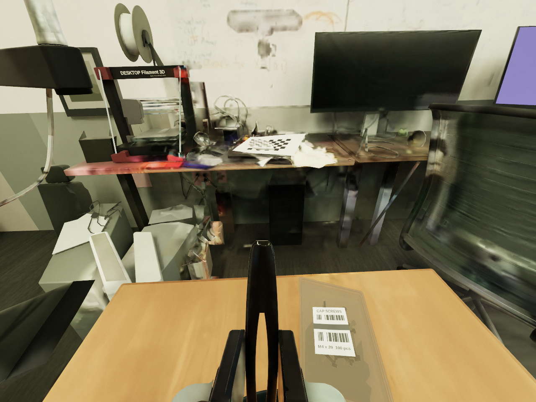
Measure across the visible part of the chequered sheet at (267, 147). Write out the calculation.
Real size ≈ 35.4 cm
Endpoints: (234, 148), (304, 146)
Size in the image = √((304 − 234)² + (148 − 146)²) = 70 px
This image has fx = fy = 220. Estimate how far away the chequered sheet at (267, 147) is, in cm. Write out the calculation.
Depth = focal length × real size ÷ size in the image = 220 × 35.4 ÷ 70 = 111.3 cm
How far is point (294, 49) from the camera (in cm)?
127.0
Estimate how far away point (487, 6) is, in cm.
119.5
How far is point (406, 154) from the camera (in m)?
1.04
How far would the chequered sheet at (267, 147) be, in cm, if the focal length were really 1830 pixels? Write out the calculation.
Depth = focal length × real size ÷ size in the image = 1830 × 35.4 ÷ 70 = 925.5 cm
